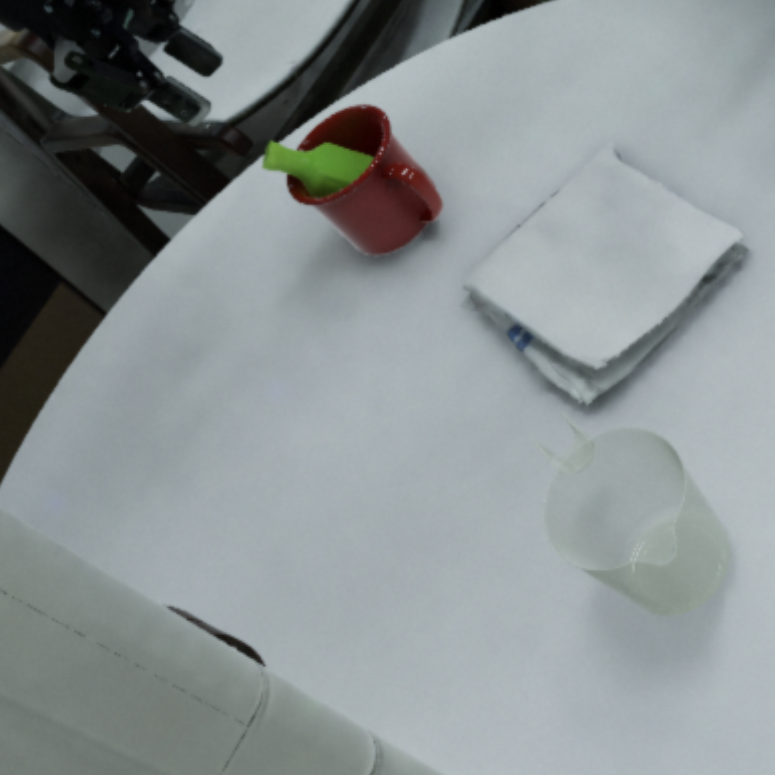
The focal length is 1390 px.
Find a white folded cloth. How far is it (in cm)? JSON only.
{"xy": [605, 298], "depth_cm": 88.9}
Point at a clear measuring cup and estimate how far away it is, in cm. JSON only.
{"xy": [651, 500], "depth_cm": 78.7}
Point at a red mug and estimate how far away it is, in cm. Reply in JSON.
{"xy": [410, 203], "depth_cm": 102.9}
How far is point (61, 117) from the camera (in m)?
1.870
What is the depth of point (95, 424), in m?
1.128
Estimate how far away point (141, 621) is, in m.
0.396
